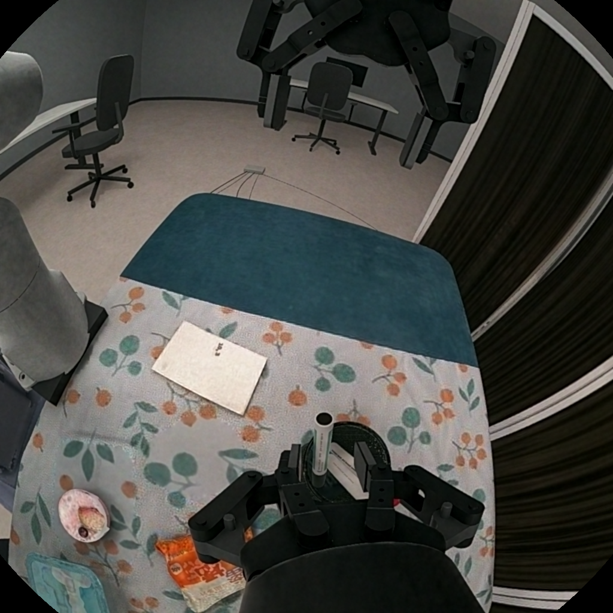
3D distance between the spot at (188, 358) and the pink round container @ (84, 512)	0.253 m.
farthest of the white card @ (225, 364) and the black capped marker @ (322, 428)	The white card.
the spot at (442, 344) distance from viewpoint	0.471 m.
lens-to-pink round container @ (84, 512) distance	0.161 m.
the spot at (48, 461) distance from viewpoint	0.199 m.
the spot at (188, 358) distance from lens	0.349 m.
closest between the spot at (369, 34) and the spot at (531, 279)	The spot at (369, 34).
camera depth of the spot at (212, 438)	0.295 m.
